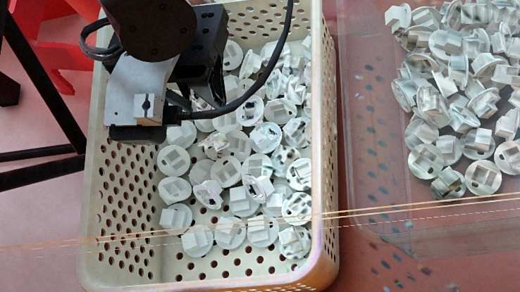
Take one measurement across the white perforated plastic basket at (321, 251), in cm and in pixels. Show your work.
Real size: about 22.5 cm
Edges: (78, 280), (338, 253)
Size in the image = sqrt((338 - 78)^2 + (280 - 253)^2) = 261 px
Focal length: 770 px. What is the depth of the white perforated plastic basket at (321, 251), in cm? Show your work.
Depth = focal length * real size / size in the image = 770 * 22.5 / 261 = 66.4 cm
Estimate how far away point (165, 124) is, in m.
0.635
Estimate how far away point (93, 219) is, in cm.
68.7
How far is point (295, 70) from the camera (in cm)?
79.5
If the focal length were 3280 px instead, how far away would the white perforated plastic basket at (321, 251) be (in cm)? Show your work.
Depth = focal length * real size / size in the image = 3280 * 22.5 / 261 = 282.8 cm
